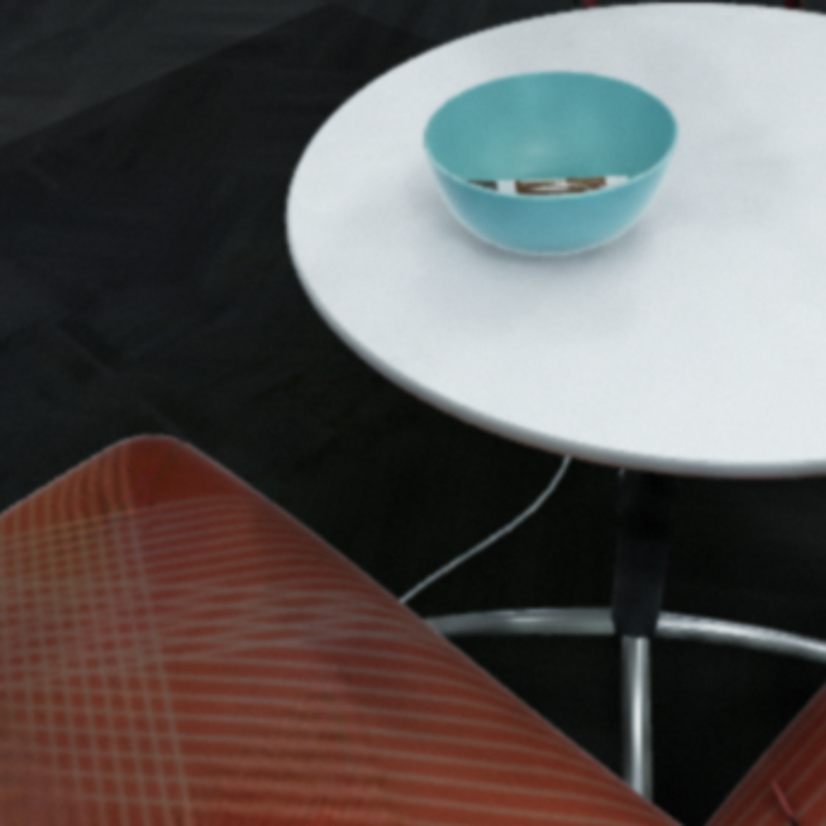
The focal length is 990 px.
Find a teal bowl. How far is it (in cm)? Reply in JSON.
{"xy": [502, 119], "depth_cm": 74.6}
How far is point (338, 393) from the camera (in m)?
1.619
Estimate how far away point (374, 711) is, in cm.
72.7
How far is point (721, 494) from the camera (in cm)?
140.0
